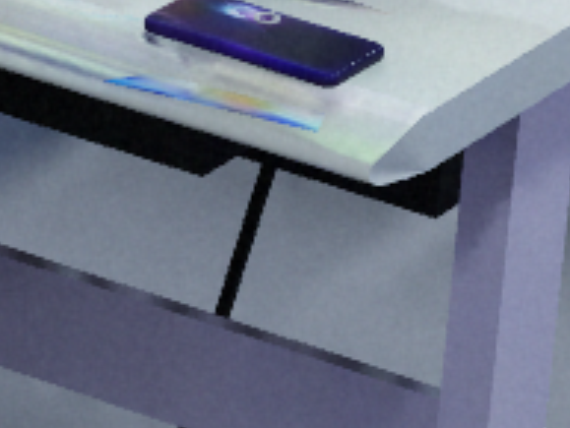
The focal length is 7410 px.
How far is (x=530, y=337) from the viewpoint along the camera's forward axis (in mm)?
4669

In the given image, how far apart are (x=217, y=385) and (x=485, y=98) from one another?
47.9 centimetres

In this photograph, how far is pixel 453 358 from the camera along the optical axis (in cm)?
464.9

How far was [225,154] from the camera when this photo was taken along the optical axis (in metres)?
4.585

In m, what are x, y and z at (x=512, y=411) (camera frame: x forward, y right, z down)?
(4.677, 0.144, 0.125)

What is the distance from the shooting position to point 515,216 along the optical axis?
15.089 feet

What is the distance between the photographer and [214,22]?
4.434 meters

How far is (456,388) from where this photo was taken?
15.271ft

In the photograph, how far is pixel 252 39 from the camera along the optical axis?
173.77 inches

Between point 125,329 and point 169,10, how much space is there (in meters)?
0.459

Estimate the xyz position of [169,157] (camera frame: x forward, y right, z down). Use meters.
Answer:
(4.574, -0.071, -0.035)

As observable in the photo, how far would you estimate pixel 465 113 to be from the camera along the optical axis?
14.442 ft

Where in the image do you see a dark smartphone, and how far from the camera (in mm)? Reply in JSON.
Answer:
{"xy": [296, 57], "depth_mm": 4395}
